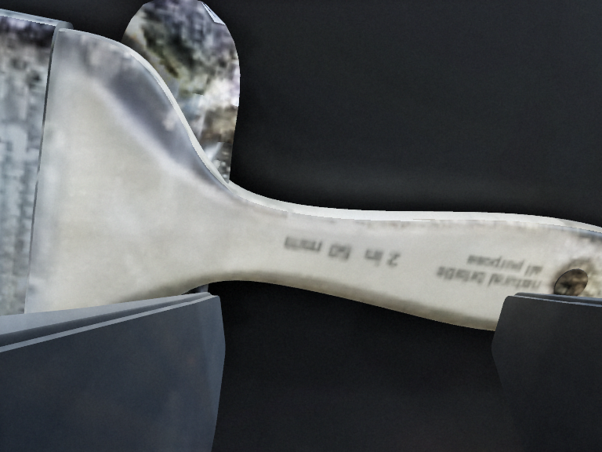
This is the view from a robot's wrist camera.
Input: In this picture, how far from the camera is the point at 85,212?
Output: roughly 0.093 m
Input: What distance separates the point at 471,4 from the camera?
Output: roughly 0.100 m
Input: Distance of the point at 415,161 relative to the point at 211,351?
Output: roughly 0.054 m
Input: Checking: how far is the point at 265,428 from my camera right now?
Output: roughly 0.130 m
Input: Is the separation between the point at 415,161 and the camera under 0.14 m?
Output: yes
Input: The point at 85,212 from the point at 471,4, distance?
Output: roughly 0.071 m
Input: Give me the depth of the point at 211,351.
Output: roughly 0.077 m
